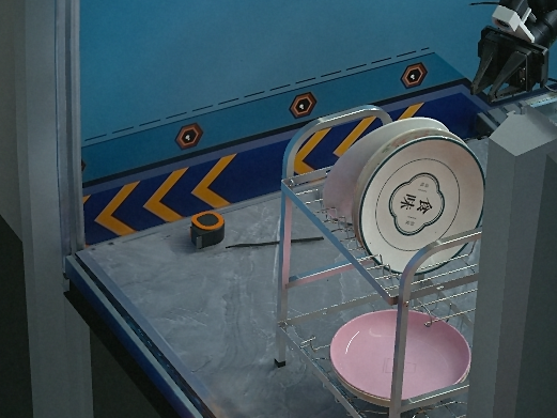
Estimate the distance from the camera to the point at <307, 41>. [cm] Number only.
Answer: 506
How far is the silver dish rack near <281, 324> from where the picture was taken in cm? Number only.
Answer: 471
please estimate depth for the point at <430, 152>
[cm] Number only.
Answer: 446
What's the camera's distance to the point at <308, 20> in cm? Number only.
Answer: 504
what depth is the point at <500, 66> at
[cm] Number only.
Answer: 467
How far into the scene is the point at <135, 30>, counting from the camera in cm? Number only.
Answer: 489
Camera distance of the point at <263, 415> in cm? Number only.
Answer: 467
Let me know the depth of the point at <118, 277>. [cm] Number only.
Answer: 493
